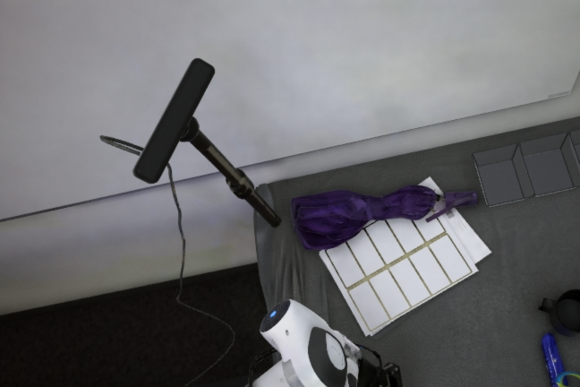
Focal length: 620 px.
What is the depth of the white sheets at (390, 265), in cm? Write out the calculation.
Real size ≈ 27.7 cm
Edge pixels: (342, 293), (452, 231)
Size in the image = √((452 − 342)² + (293 − 231)²) = 126 px
Depth = focal length × real size ÷ size in the image = 620 × 27.7 ÷ 126 = 136.3 cm
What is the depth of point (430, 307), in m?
1.319
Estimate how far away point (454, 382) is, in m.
1.264
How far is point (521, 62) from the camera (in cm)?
114.0
